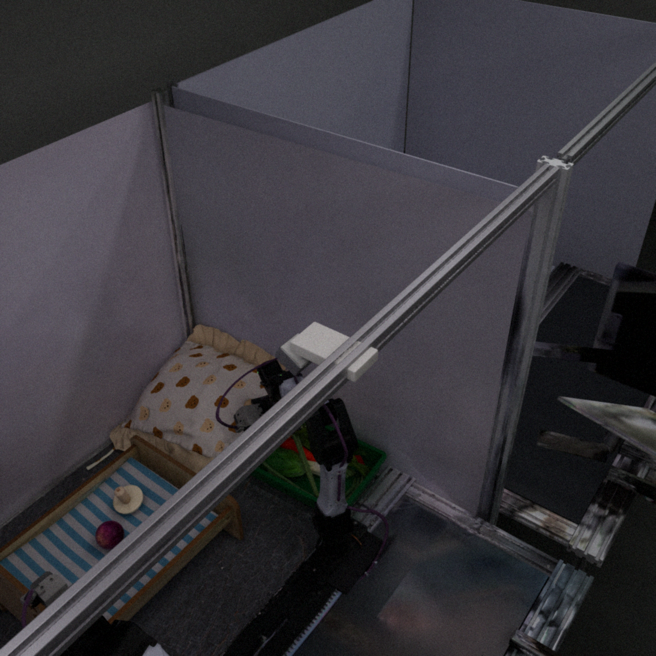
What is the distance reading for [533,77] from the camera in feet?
8.515

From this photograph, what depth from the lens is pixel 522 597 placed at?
177.5 cm

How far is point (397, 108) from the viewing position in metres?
2.900

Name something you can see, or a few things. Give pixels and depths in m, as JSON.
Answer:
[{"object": "mushroom", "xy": [130, 498], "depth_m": 1.866}, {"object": "purple onion", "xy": [104, 539], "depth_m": 1.751}]

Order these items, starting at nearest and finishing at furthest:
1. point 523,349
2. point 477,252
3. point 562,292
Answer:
point 477,252
point 523,349
point 562,292

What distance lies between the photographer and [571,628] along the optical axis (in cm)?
253.0

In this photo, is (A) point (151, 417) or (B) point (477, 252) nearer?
(B) point (477, 252)

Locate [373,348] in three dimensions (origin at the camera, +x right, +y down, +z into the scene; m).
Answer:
(0.060, 0.027, 0.966)

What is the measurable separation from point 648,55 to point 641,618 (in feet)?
6.144

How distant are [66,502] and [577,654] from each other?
1722mm

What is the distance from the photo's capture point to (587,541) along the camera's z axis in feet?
6.231

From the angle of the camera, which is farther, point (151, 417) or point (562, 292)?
point (562, 292)

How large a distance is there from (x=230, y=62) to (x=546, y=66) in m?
1.149

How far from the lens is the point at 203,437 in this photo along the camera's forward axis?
2.025m

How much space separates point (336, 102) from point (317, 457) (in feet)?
4.546

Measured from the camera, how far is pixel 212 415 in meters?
2.050

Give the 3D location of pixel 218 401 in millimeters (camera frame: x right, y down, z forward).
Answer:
(-307, 205, 2073)

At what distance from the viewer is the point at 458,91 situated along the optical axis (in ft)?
9.168
